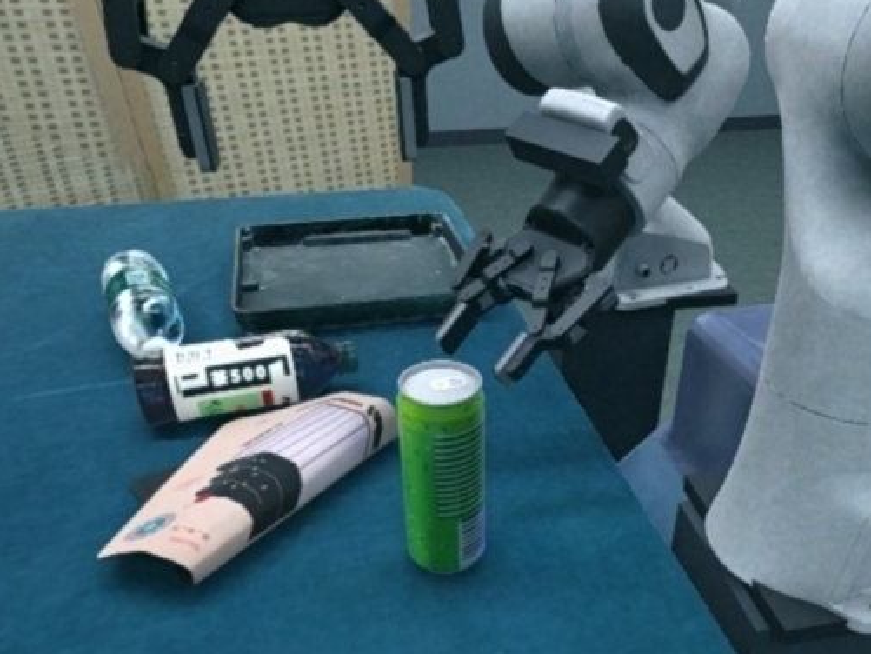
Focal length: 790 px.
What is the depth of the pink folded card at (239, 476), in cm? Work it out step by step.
Physical size ≈ 21.4 cm
Opposite edges: (136, 552), (353, 393)
Size in pixels = √((353 - 136)² + (552 - 393)²) = 269 px
Depth = focal length · physical size / size in pixels = 790 · 21.4 / 269 = 62.8 cm
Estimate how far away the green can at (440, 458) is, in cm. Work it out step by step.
Physical size ≈ 15.1 cm
Opposite edges: (440, 360), (440, 573)
Size in pixels = 573 - 360 = 213 px
Depth = focal length · physical size / size in pixels = 790 · 15.1 / 213 = 56.0 cm
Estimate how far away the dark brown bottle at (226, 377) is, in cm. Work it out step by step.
Physical size ≈ 17.5 cm
Opposite edges: (135, 390), (340, 361)
Size in pixels = √((340 - 135)² + (390 - 361)²) = 207 px
Depth = focal length · physical size / size in pixels = 790 · 17.5 / 207 = 66.8 cm
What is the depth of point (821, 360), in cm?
46.9
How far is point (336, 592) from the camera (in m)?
0.552
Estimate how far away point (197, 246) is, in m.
1.071
